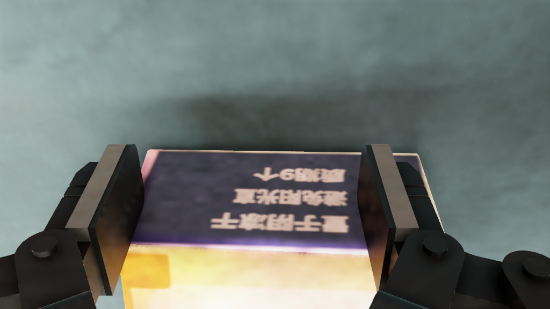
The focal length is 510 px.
### Say the depth of the spot at pixel (440, 130). In metres, please.
0.174 m

### Say the depth of the spot at pixel (114, 93). In metres, please.
0.167 m

### Say the depth of the spot at pixel (250, 263). In metres, please.
0.141 m

### Say the depth of the spot at pixel (518, 16). In metres, please.
0.152 m

